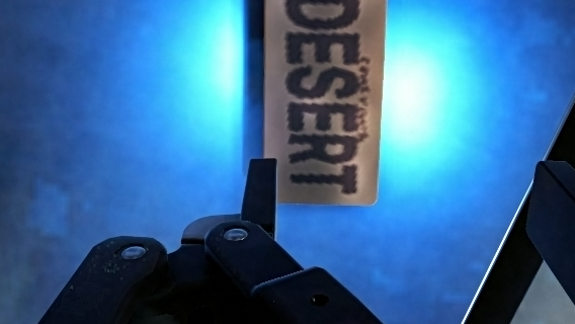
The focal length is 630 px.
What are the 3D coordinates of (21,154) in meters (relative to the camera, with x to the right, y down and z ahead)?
(-0.101, -0.003, 0.240)

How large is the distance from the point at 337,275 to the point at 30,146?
5.13 inches

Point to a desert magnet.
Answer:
(304, 118)

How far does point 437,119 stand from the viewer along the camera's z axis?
23.3 centimetres

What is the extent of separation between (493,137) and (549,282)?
0.071 m

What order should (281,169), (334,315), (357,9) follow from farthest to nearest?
(281,169), (357,9), (334,315)

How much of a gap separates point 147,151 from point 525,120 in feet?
0.462

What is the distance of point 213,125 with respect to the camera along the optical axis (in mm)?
235

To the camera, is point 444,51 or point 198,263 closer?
point 198,263

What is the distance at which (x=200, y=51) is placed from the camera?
0.223 meters

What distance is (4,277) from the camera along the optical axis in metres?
0.262

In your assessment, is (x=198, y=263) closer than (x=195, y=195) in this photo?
Yes

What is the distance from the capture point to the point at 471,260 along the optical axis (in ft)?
0.844

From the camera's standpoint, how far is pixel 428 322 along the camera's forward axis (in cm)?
27.0

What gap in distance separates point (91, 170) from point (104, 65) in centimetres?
4.2

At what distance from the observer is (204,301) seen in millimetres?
116

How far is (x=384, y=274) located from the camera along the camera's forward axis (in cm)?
26.0

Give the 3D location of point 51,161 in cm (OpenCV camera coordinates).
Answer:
(-9.0, 0.0, 24.1)
